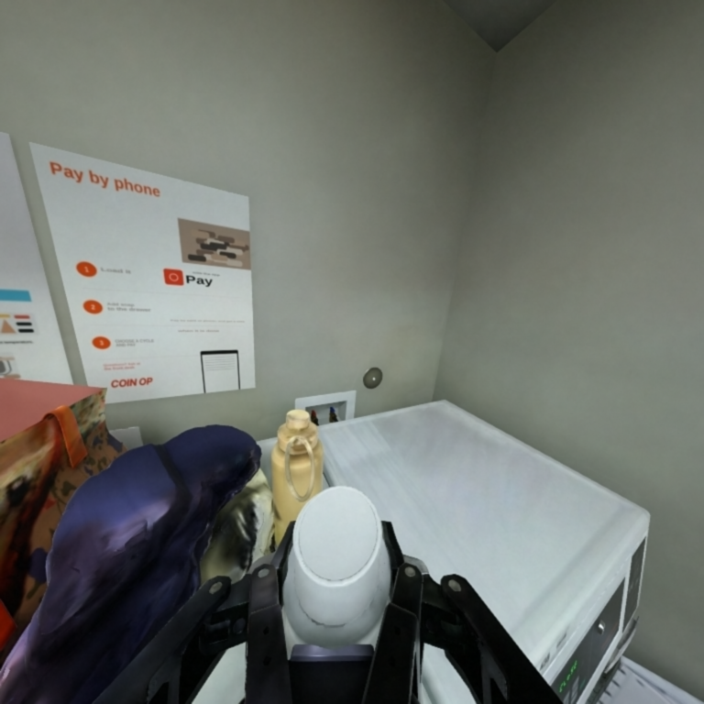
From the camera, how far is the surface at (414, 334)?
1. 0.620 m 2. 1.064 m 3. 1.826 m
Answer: 2
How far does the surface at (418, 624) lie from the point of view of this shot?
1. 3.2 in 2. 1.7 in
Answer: 1
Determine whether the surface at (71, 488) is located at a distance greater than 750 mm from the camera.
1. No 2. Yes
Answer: 1
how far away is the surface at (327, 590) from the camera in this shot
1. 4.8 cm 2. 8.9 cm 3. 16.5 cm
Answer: 2
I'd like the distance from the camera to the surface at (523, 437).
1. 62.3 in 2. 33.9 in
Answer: 2
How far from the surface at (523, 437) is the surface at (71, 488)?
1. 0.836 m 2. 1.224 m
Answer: 2
